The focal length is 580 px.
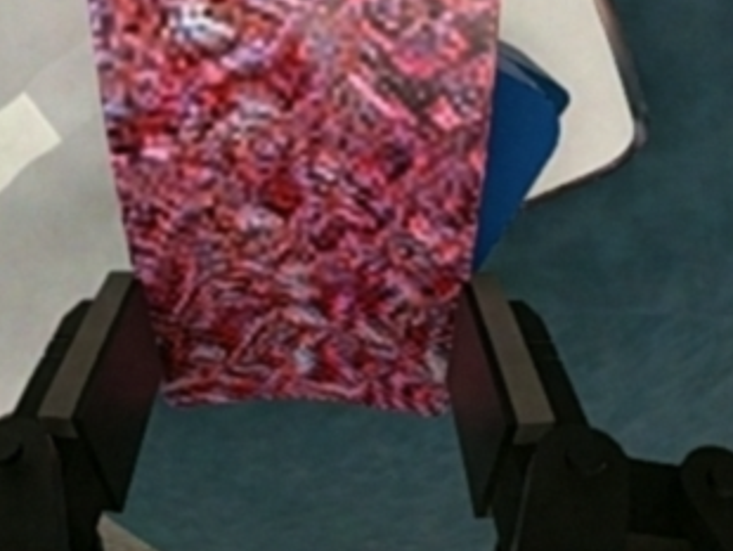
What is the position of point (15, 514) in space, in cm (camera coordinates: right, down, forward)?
(-3.8, 2.7, 5.2)

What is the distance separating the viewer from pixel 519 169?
0.098 metres

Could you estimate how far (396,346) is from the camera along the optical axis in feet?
0.346

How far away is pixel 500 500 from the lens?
75 mm

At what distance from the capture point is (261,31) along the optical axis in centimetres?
7.6

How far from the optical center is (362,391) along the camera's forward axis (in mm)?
113

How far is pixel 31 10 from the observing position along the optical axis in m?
0.128

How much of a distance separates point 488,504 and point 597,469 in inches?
0.94

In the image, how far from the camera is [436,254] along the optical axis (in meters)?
0.093

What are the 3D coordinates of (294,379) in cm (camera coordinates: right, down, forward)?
(-1.4, 2.1, 11.3)

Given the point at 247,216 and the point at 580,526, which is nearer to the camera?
the point at 580,526

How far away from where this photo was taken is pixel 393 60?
78mm

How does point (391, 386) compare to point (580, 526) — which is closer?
point (580, 526)

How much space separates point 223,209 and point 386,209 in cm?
2.6

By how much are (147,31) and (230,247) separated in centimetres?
3.8

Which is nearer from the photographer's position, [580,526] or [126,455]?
[580,526]

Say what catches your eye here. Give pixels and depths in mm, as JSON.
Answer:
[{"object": "pink patterned card", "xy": [360, 176], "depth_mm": 88}]

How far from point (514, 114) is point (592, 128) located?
7.7cm
